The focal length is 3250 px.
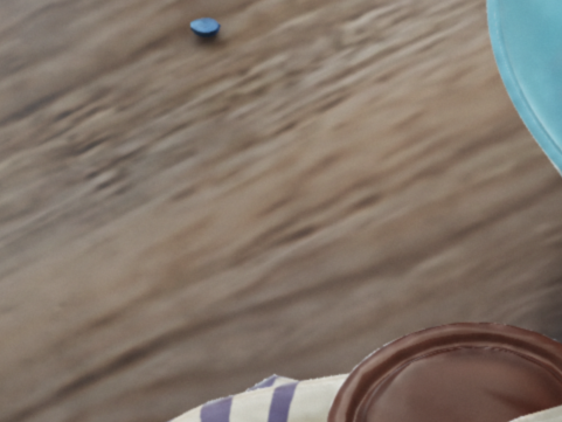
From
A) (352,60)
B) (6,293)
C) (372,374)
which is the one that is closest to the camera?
(372,374)

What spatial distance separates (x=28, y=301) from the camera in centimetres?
65.3

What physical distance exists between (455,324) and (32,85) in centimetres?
22.6

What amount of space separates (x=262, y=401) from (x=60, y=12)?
6.49 inches

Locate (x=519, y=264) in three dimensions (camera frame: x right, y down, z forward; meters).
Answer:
(0.048, 0.011, 0.653)

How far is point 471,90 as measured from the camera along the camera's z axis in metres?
0.690

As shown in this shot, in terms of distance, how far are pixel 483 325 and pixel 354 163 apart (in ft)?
0.614

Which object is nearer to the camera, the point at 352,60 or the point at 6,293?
the point at 6,293

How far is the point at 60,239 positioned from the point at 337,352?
66 mm

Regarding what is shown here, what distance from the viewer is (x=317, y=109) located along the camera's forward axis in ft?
2.259

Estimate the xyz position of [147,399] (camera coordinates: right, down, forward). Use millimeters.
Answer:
(-26, 37, 633)

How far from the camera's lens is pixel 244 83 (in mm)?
696

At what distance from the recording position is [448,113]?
68.5cm

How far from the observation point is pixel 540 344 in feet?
1.602

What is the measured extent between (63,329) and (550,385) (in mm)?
185

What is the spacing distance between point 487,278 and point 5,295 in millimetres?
97

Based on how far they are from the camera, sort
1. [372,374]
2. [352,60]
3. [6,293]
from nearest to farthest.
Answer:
1. [372,374]
2. [6,293]
3. [352,60]

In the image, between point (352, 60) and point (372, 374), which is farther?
point (352, 60)

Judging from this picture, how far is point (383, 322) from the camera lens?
2.113 ft

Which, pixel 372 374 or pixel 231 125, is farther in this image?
pixel 231 125

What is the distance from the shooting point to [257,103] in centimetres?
69.1

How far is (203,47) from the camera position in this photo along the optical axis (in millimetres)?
705

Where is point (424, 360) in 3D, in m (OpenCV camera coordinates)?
(0.022, 0.022, 0.488)
